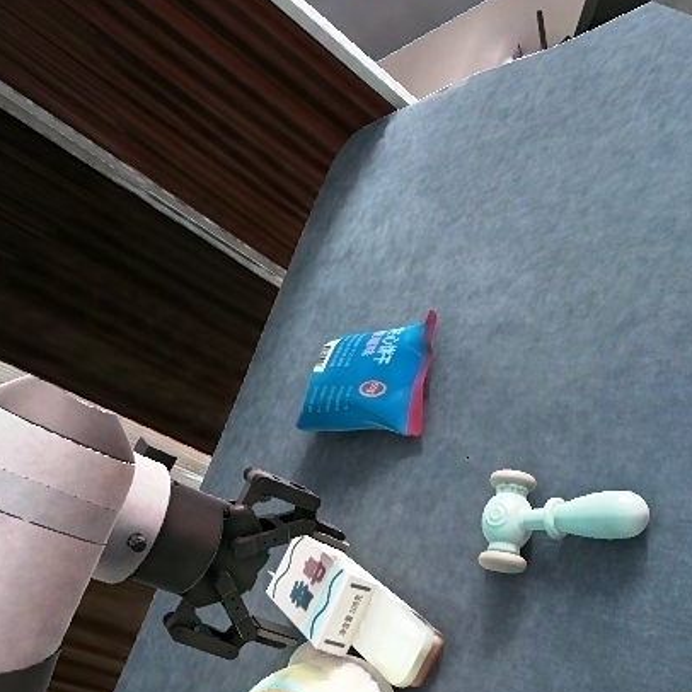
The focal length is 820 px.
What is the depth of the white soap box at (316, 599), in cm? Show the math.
Real span: about 6.5 cm
Edges: (296, 626), (347, 560)
Span in the image = sqrt((347 - 296)^2 + (626 - 560)^2) = 83 px
Distance = focal length * real span / span in the image = 820 * 6.5 / 83 = 64.2 cm
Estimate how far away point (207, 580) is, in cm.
60.1
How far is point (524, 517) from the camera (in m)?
0.575
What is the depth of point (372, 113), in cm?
108.6
